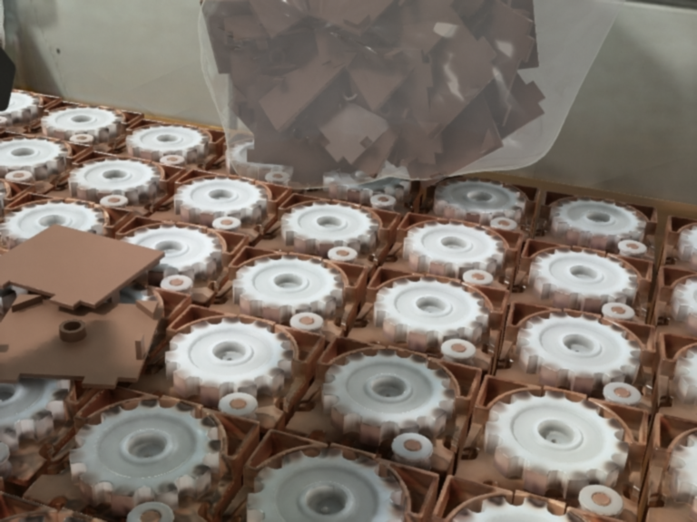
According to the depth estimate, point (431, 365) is 13.3 inches from the camera.
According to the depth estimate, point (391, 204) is 18.0 inches from the camera.
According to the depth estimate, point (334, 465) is 11.1 inches from the camera.
